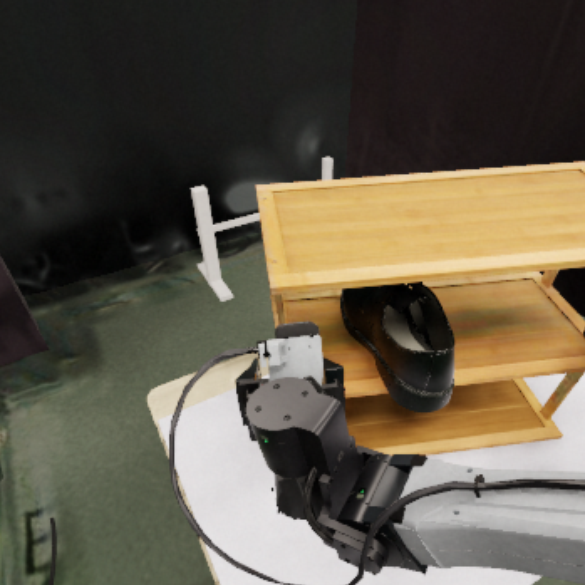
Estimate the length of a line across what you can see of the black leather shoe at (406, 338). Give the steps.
Physical size: about 10.5 cm
Edge pixels: (375, 359), (444, 313)
Size in pixels = sqrt((444 - 375)^2 + (359 - 313)^2) = 83 px
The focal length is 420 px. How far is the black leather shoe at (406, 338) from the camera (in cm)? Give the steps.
Depth = focal length * physical size / size in pixels = 420 * 10.5 / 83 = 53.1 cm
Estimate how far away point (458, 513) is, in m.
0.27
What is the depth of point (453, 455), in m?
0.70
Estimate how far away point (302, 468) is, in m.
0.33
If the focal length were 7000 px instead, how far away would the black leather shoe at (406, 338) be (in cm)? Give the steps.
Depth = focal length * physical size / size in pixels = 7000 * 10.5 / 83 = 885.5 cm
